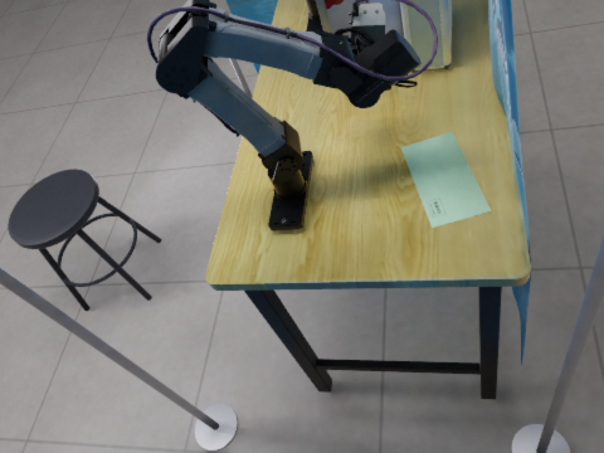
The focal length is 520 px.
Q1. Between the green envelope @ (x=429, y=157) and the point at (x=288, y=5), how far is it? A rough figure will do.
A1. Somewhere around 0.8m.

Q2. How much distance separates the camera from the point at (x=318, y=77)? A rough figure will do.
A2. Roughly 0.8m from the viewpoint.

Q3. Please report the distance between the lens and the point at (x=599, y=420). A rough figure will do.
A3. The point at (x=599, y=420) sits about 1.3m away.

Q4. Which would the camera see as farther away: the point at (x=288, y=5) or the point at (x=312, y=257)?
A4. The point at (x=288, y=5), it's more distant.

